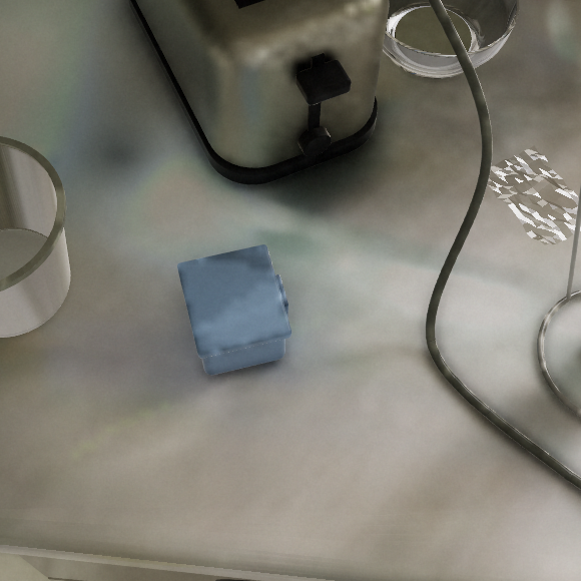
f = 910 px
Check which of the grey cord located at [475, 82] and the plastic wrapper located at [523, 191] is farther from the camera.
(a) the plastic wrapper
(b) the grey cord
(a) the plastic wrapper
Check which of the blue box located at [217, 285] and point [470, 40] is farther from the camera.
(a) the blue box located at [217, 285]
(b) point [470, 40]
(b) point [470, 40]
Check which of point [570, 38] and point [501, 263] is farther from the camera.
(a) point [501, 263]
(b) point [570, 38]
(b) point [570, 38]
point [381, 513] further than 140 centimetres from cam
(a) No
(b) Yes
(a) No
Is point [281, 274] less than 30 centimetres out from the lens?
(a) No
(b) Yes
(a) No
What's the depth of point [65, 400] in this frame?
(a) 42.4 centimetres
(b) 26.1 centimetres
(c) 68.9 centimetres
(c) 68.9 centimetres
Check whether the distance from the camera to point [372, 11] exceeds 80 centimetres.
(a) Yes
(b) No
(b) No
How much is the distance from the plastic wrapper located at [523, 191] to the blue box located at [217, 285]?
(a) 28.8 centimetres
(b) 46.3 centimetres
(a) 28.8 centimetres
